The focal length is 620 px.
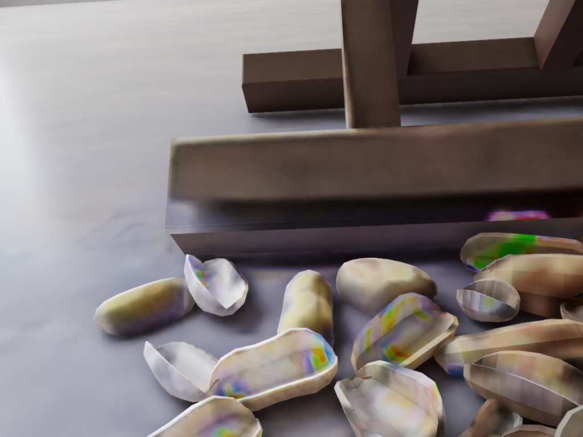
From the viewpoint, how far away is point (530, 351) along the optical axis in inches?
6.03

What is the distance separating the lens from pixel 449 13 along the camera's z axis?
1057 millimetres

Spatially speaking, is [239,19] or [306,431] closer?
[306,431]

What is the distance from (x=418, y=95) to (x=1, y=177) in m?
0.27

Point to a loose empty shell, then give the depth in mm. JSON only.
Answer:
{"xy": [238, 372], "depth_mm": 155}

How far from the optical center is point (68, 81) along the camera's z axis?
644mm

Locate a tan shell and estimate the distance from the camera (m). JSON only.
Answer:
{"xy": [145, 300], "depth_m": 0.187}

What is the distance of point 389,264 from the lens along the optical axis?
0.19 m

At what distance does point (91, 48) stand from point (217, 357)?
849mm

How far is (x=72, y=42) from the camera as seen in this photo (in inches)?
40.13

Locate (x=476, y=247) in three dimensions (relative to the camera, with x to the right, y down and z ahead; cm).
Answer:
(6.2, 1.0, 20.9)

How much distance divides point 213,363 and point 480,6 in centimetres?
114.5

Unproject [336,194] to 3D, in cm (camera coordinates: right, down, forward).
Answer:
(1.5, -0.8, 21.0)

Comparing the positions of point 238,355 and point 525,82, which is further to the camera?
point 525,82

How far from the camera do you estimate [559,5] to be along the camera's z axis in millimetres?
362

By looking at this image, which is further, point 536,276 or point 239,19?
point 239,19

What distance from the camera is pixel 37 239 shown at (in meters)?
0.26

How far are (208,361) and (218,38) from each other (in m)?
0.83

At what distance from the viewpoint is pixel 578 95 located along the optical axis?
0.43 m
